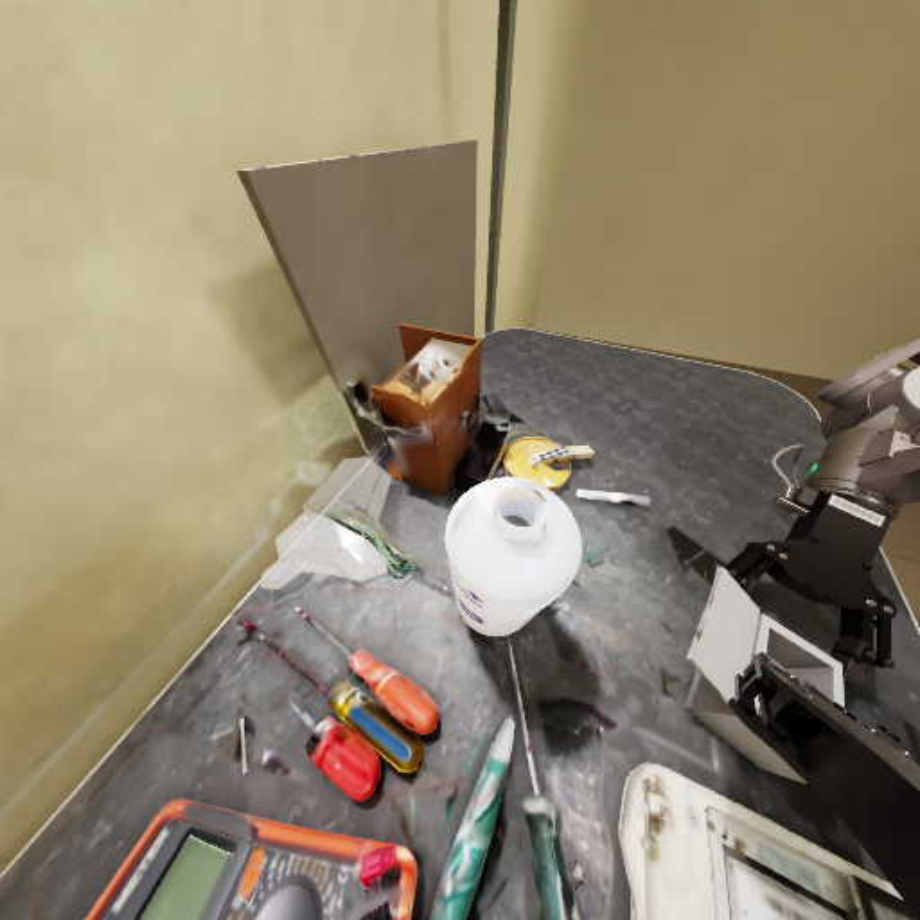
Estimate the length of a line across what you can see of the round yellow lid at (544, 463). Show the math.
Real span ≈ 10.1 cm
Endpoints: (507, 451), (571, 472)
Apparent span = √((571 - 507)² + (472 - 451)²) = 67 px
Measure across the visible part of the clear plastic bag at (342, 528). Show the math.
Real span ≈ 14.0 cm
Endpoints: (335, 469), (348, 578)
Apparent span = √((348 - 335)² + (578 - 469)²) = 110 px
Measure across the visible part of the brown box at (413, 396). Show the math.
Real span ≈ 22.2 cm
Endpoints: (398, 479), (427, 329)
Apparent span = √((427 - 398)² + (479 - 329)²) = 153 px
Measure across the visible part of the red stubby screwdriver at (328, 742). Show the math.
Real span ≈ 9.9 cm
Endpoints: (292, 708), (375, 785)
Apparent span = √((375 - 292)² + (785 - 708)²) = 113 px
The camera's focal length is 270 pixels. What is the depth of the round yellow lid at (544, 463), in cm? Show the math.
Depth = focal length × real span / apparent span = 270 × 10.1 / 67 = 40.7 cm
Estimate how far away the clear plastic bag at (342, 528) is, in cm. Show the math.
Depth = focal length × real span / apparent span = 270 × 14.0 / 110 = 34.4 cm
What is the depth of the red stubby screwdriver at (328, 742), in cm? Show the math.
Depth = focal length × real span / apparent span = 270 × 9.9 / 113 = 23.7 cm
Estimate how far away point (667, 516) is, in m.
0.375
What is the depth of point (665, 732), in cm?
24.4
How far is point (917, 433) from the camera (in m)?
0.236
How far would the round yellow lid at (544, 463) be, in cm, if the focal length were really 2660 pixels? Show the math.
Depth = focal length × real span / apparent span = 2660 × 10.1 / 67 = 401.0 cm
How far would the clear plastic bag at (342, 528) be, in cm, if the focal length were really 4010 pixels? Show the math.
Depth = focal length × real span / apparent span = 4010 × 14.0 / 110 = 510.4 cm
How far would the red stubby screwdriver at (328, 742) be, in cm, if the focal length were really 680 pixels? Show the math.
Depth = focal length × real span / apparent span = 680 × 9.9 / 113 = 59.6 cm
